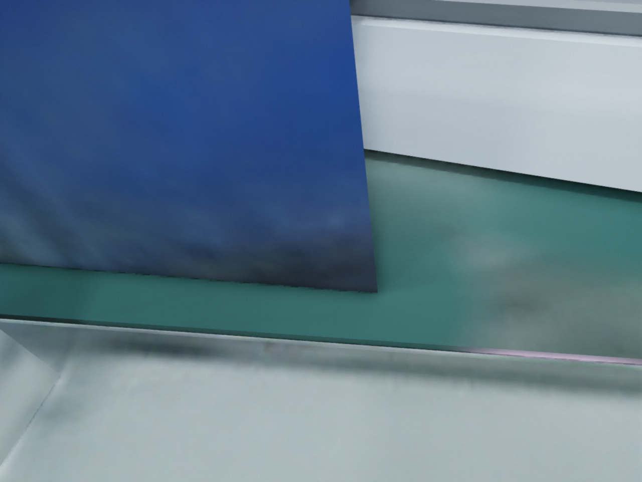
The point at (410, 111) is more remote from the camera than the point at (284, 132) by 5 centimeters.
From the point at (284, 132) to the point at (24, 159) it is 6 centimeters.
The real-world distance between the point at (410, 111) and the point at (121, 23) is approximately 9 centimeters.
The distance between the lens and the point at (121, 23) is 8 centimeters.
